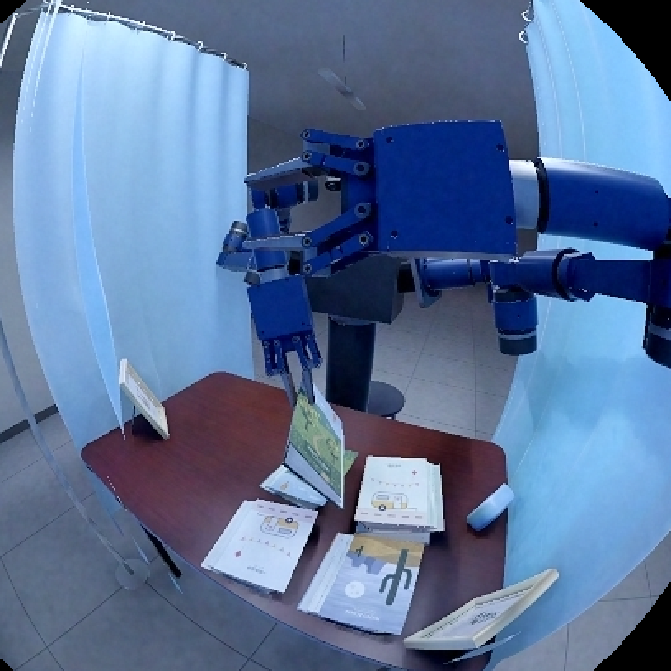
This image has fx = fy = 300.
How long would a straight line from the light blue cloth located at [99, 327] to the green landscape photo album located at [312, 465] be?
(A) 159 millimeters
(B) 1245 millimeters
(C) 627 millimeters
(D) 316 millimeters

D

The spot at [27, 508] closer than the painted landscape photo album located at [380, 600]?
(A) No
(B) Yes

A

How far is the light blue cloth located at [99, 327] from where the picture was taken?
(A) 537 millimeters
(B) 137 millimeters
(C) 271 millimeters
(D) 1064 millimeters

C

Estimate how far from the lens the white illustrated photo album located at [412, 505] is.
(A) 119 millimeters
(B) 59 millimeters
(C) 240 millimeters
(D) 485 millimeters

D

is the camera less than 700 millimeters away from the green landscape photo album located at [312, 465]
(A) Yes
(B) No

A

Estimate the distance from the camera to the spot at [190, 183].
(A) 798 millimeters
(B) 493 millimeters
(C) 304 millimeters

A

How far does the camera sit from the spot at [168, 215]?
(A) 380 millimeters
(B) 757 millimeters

B

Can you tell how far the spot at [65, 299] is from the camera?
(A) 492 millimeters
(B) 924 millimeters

A

